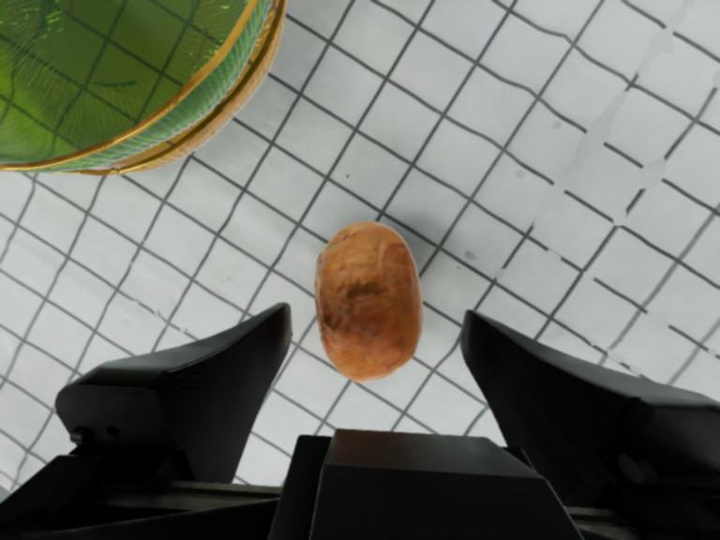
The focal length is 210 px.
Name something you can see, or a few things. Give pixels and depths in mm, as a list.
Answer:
- orange brown potato [361, 261]: 93 mm

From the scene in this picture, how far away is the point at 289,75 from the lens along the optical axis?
150 millimetres

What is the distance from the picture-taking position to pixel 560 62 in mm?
141

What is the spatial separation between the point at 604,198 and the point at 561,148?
45 mm

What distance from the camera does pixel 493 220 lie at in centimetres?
15.0

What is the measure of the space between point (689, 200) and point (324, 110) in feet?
0.842

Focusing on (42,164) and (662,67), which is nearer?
(42,164)

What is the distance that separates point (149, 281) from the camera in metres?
0.163

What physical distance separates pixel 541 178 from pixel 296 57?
0.625 ft

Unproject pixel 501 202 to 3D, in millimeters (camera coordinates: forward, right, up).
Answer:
(149, 99, 48)

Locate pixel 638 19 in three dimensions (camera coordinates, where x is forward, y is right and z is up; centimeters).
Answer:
(13.9, 18.2, 16.4)

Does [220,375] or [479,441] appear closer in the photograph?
[479,441]

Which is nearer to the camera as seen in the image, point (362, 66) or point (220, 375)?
point (220, 375)

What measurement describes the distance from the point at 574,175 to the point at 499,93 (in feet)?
0.251

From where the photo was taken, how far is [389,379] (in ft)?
0.523

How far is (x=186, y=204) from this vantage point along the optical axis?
0.159 m

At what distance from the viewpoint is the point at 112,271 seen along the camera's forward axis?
165mm

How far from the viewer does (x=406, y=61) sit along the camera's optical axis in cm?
14.6
